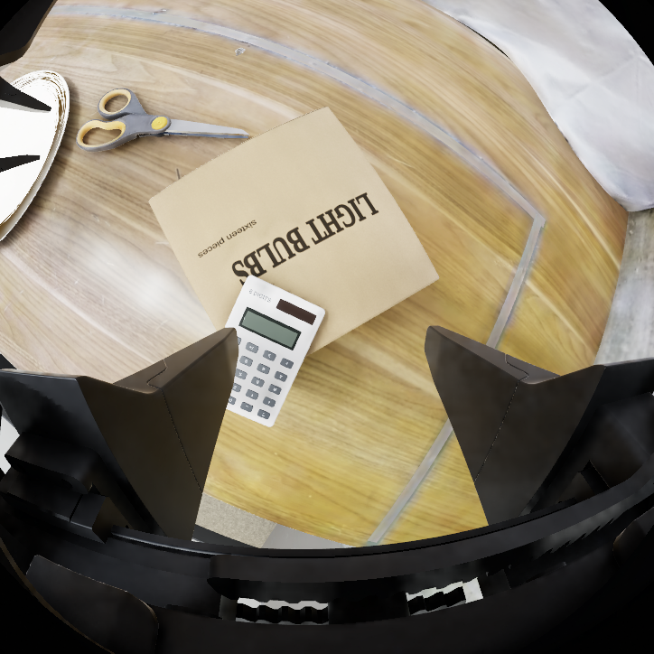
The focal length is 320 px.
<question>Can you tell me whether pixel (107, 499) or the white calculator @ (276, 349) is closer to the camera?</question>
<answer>pixel (107, 499)</answer>
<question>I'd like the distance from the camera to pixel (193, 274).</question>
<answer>19.2 cm</answer>
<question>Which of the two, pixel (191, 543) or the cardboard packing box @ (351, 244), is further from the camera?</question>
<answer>the cardboard packing box @ (351, 244)</answer>
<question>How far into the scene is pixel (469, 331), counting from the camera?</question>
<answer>32.4 cm</answer>
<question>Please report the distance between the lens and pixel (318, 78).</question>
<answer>27.4 cm</answer>
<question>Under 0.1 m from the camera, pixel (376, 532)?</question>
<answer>no</answer>
